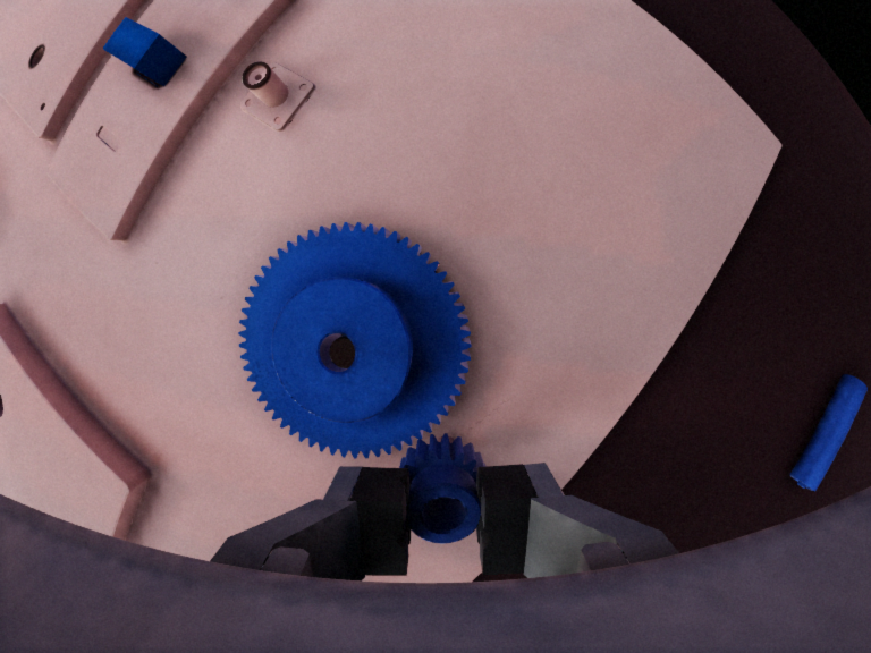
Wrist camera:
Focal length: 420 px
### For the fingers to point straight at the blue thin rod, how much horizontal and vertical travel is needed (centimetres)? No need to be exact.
15 cm to the right and 3 cm down to line up with the blue thin rod.

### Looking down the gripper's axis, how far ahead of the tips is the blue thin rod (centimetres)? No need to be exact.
The blue thin rod is 2 cm ahead.

